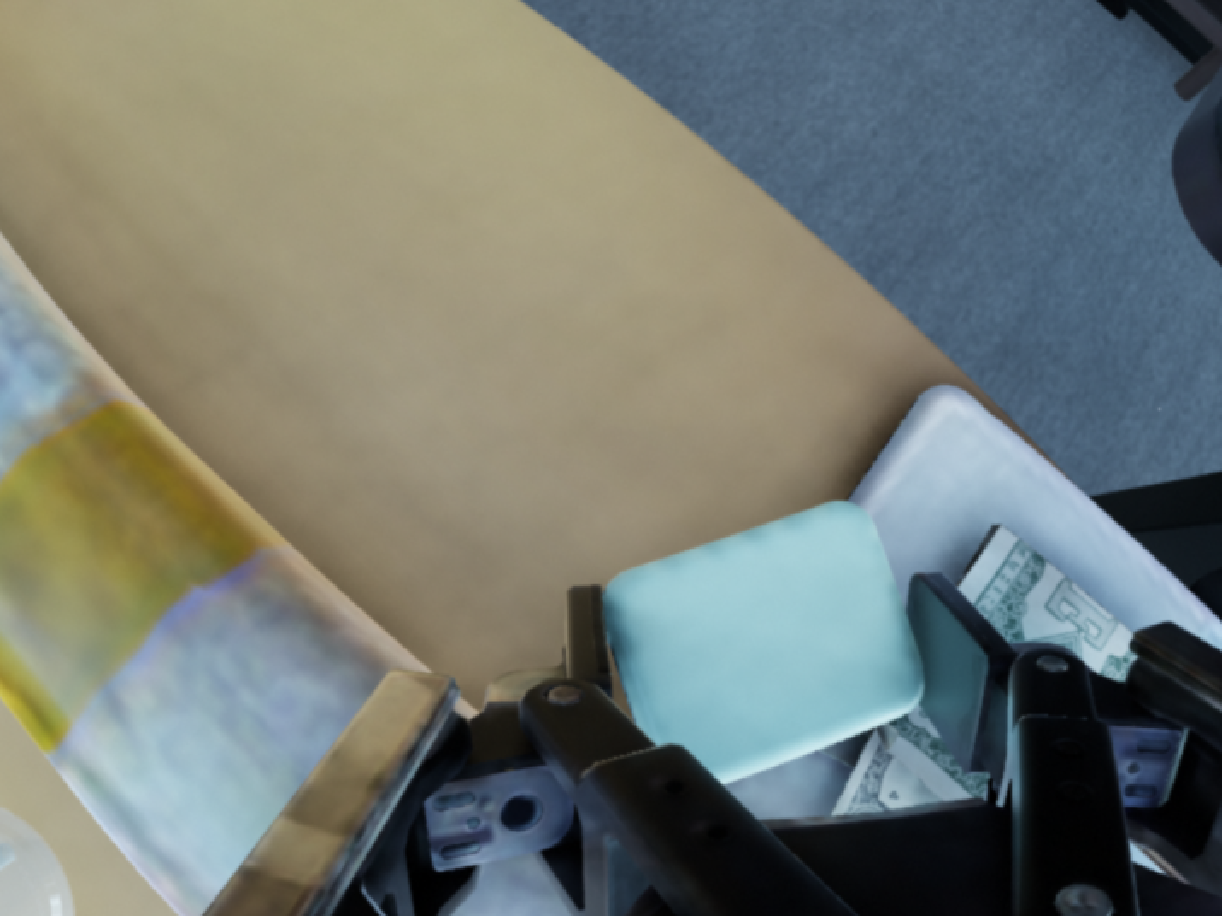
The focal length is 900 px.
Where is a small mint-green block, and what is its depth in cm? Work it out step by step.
Location: (800, 616)
Edge pixels: (625, 693), (902, 600)
Size in the image = sqrt((902 - 625)^2 + (693 - 600)^2) = 292 px
Physical size: about 5.2 cm
Distance from the camera = focal length * physical size / size in the image = 900 * 5.2 / 292 = 16.0 cm
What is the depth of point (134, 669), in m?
0.144
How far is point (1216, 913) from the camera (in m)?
0.069
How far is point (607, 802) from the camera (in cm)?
9.0
